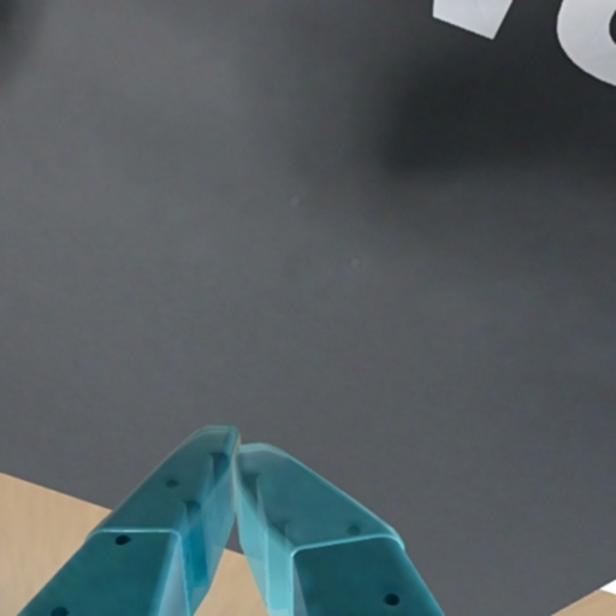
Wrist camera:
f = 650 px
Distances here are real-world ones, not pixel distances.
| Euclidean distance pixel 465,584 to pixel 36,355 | 20 centimeters. |
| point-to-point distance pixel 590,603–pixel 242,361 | 19 centimeters. |
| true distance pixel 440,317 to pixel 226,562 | 21 centimeters. |
